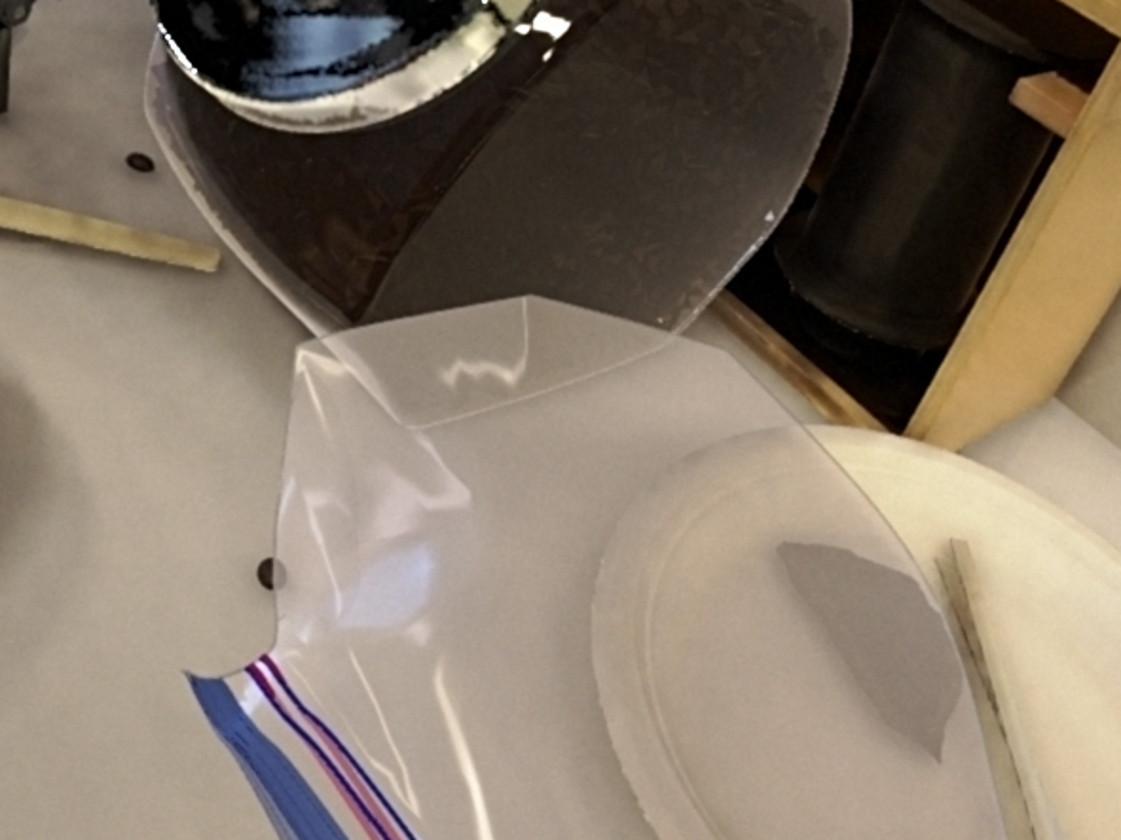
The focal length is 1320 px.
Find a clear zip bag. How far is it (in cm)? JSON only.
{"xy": [697, 787], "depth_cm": 29.4}
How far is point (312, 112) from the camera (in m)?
0.341
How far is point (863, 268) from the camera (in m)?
0.503
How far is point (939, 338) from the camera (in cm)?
51.4
